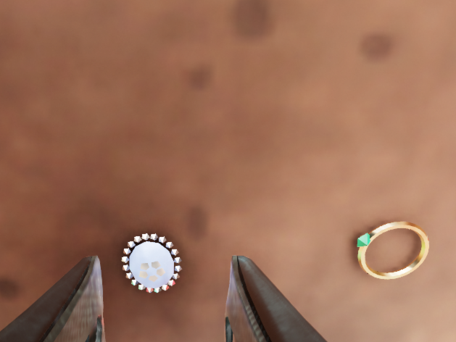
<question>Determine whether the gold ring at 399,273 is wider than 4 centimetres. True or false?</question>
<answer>False</answer>
